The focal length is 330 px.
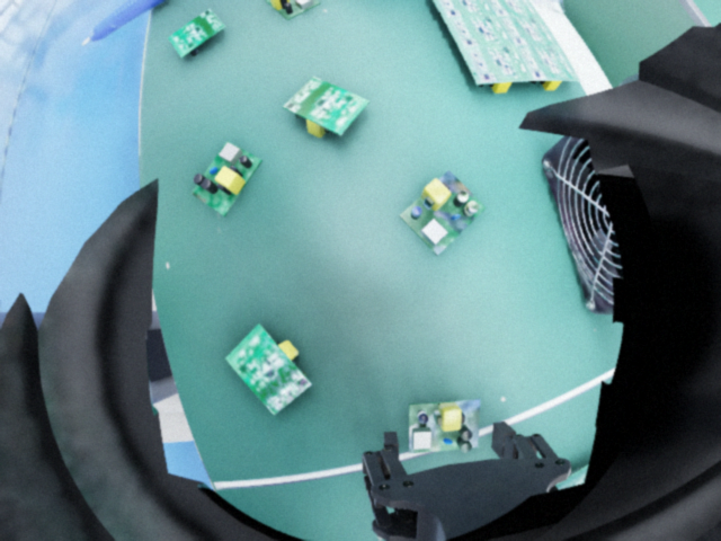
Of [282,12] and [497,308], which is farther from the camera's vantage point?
[282,12]

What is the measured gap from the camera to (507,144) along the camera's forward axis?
21.3cm

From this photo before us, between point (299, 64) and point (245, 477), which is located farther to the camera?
point (299, 64)

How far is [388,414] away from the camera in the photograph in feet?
0.660

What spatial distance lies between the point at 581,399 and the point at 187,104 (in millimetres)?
392

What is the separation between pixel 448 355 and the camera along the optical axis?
0.665 ft

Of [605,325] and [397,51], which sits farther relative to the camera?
[397,51]

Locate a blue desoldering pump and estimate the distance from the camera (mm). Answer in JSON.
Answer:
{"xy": [97, 33], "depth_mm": 231}

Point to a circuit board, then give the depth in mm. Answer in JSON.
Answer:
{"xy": [457, 433], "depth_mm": 196}

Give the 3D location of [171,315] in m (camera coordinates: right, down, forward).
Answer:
(-0.138, 0.033, 0.214)

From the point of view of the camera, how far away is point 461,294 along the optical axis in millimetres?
206

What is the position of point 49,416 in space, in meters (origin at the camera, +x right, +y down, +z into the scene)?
(-0.015, 0.007, 0.009)

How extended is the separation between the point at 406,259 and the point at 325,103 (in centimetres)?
11.9

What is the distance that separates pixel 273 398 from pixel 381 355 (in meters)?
0.073

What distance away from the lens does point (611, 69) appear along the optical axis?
0.229m

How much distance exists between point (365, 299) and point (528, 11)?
0.291 m

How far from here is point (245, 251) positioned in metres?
0.215

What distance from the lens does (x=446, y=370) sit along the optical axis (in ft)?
0.663

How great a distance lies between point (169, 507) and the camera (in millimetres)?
13
